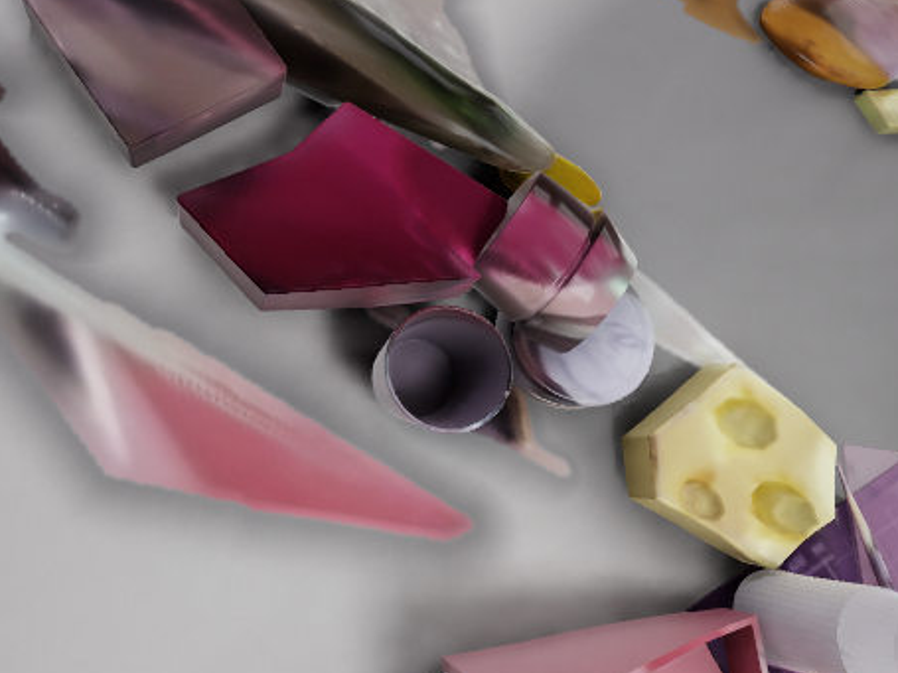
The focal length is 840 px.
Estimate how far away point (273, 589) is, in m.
0.257
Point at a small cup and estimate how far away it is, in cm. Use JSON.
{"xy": [421, 387], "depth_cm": 27.5}
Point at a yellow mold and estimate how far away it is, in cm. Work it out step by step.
Location: (729, 472)
Edges: (688, 530), (787, 401)
Size in the image = √((787 − 688)² + (530 − 401)²) = 163 px
True size ≈ 5.4 cm
Distance = focal length × true size / size in the image = 840 × 5.4 / 163 = 27.8 cm
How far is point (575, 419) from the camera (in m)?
0.285
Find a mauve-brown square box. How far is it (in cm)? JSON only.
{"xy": [141, 83], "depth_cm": 26.6}
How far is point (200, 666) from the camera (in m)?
0.248
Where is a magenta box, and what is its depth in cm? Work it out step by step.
Location: (429, 216)
Edges: (240, 289), (456, 169)
Size in the image = √((456 − 240)² + (289 − 169)²) = 247 px
True size ≈ 7.8 cm
Distance = focal length × true size / size in the image = 840 × 7.8 / 247 = 26.5 cm
